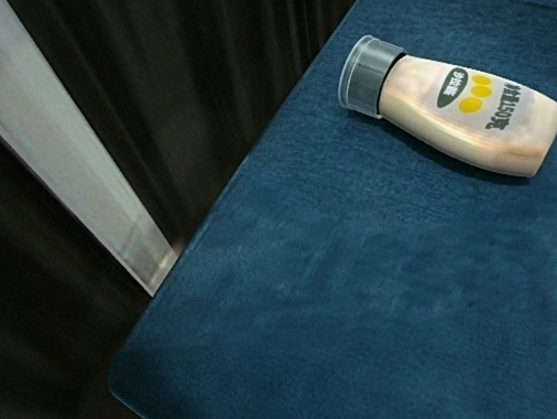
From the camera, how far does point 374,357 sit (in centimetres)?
26.3

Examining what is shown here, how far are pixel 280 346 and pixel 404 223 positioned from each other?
115mm

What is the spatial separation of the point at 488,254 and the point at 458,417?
0.10m

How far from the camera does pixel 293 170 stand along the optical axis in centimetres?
33.9

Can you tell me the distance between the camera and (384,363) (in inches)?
10.24

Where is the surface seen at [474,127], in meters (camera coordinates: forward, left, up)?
(0.277, -0.125, 0.052)

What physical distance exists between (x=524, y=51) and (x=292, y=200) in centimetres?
23.1

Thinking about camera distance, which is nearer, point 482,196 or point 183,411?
point 183,411

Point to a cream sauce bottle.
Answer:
[476, 130]

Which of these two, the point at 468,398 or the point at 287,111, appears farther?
the point at 287,111

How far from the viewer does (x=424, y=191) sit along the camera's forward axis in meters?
0.31

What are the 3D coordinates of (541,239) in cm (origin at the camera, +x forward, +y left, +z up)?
(27.8, -16.7, -1.9)

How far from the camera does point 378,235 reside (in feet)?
0.98

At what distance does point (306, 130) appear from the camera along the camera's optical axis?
356 mm

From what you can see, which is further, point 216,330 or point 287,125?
point 287,125

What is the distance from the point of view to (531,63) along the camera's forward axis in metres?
0.35

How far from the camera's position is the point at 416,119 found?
29.8 centimetres

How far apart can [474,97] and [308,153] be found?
12.4 cm
